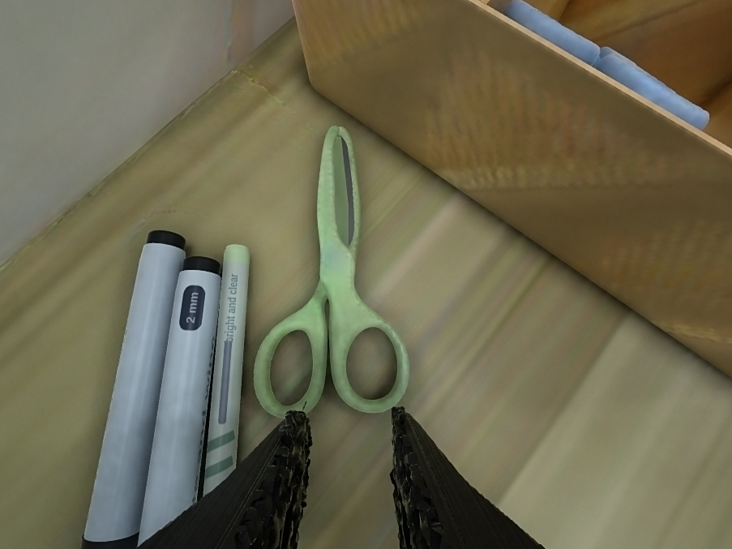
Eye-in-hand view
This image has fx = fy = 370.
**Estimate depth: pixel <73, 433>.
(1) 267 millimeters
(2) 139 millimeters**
(2)

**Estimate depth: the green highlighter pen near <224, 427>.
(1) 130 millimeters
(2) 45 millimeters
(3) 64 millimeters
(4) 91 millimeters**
(1)

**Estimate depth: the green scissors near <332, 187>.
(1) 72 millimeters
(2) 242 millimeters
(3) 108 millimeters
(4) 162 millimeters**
(4)

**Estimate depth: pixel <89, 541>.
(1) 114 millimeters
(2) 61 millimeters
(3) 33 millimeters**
(1)

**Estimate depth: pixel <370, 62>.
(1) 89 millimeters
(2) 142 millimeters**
(2)

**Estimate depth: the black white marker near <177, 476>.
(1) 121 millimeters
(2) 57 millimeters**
(1)

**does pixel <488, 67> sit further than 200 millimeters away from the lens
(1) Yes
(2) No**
(2)

